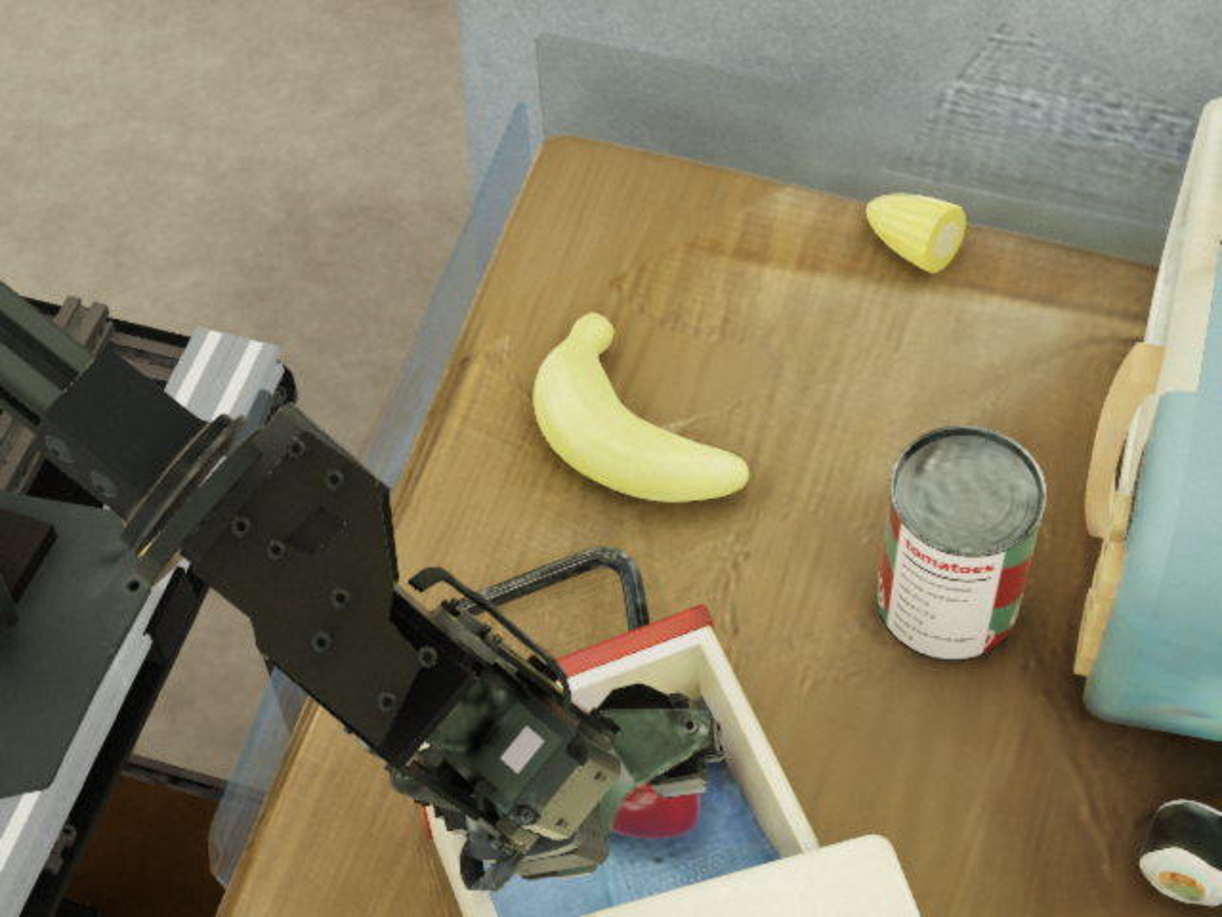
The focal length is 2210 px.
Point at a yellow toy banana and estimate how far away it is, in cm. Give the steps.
Pixel: (661, 455)
Endpoints: (550, 353), (692, 500)
Size in pixels = √((692 − 550)² + (500 − 353)²) = 204 px
Physical size ≈ 8.7 cm
Depth = focal length × physical size / size in pixels = 2210 × 8.7 / 204 = 94.2 cm
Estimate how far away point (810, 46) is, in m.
1.010
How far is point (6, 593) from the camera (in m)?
0.855
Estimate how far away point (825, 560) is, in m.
0.885
